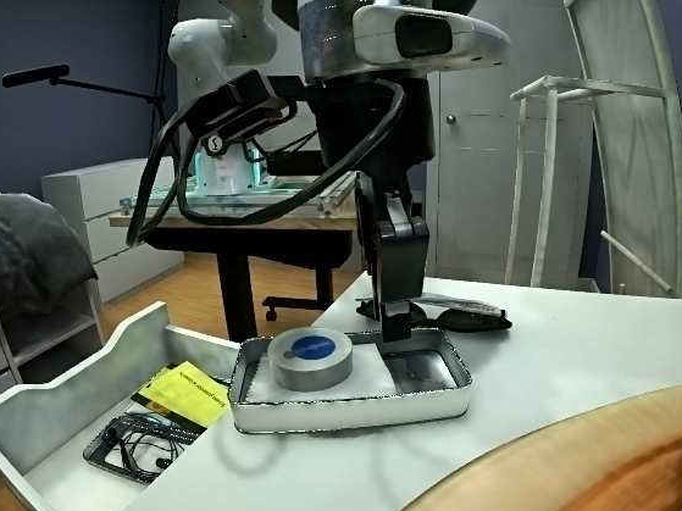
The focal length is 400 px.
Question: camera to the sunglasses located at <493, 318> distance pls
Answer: The depth is 34.5 centimeters.

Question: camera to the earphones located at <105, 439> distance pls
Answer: The depth is 34.0 centimeters.

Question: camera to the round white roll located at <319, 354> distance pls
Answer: The depth is 24.3 centimeters.

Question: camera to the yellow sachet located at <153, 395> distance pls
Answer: The depth is 42.3 centimeters.

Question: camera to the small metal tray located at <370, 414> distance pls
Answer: The depth is 22.1 centimeters.

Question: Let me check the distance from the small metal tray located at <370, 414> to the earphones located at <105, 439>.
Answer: ~33.7 centimeters

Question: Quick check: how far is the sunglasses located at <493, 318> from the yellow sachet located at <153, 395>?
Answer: Roughly 40.7 centimeters.

